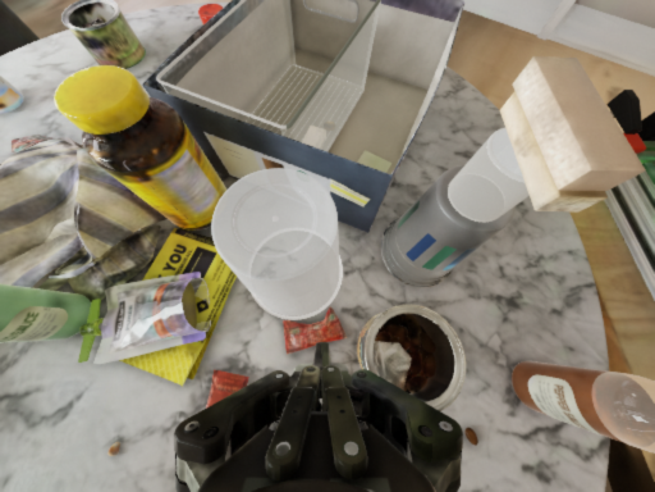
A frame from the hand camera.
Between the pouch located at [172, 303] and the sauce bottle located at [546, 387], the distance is 354 millimetres.
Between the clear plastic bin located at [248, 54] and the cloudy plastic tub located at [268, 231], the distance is 310 millimetres.
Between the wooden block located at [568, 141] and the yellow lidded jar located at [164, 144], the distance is 264 millimetres.
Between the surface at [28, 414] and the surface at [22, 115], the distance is 441 millimetres.
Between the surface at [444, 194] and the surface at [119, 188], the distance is 321 millimetres.
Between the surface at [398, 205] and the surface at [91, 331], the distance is 383 millimetres.
